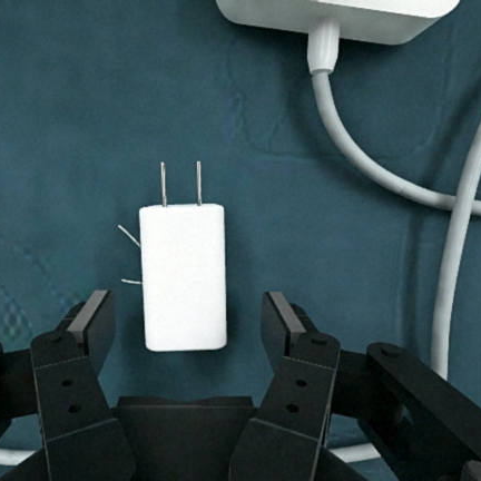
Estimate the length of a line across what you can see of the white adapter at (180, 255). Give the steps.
True span ≈ 2.9 cm
Opposite edges: (141, 257), (224, 254)
Span in the image = sqrt((224 - 141)^2 + (257 - 254)^2) = 83 px
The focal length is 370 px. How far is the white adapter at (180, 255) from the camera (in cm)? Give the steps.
Depth = focal length * true span / span in the image = 370 * 2.9 / 83 = 12.9 cm
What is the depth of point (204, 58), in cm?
16.4
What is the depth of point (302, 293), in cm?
17.8
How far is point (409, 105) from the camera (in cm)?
16.8
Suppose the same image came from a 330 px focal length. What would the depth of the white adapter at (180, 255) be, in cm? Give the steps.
Depth = focal length * true span / span in the image = 330 * 2.9 / 83 = 11.5 cm
